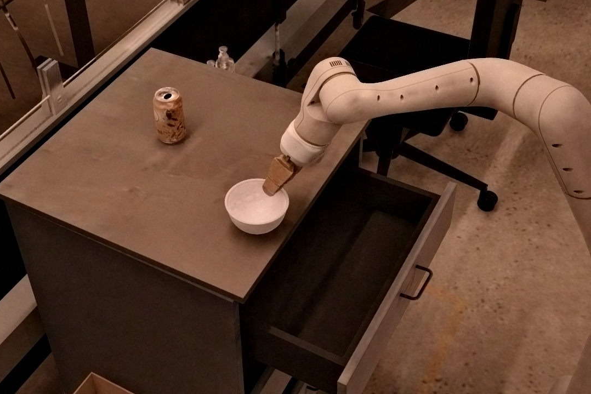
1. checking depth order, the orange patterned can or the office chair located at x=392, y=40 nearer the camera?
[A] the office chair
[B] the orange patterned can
B
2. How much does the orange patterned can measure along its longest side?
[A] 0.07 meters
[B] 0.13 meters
B
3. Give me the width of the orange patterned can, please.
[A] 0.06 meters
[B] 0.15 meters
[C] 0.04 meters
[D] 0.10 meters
A
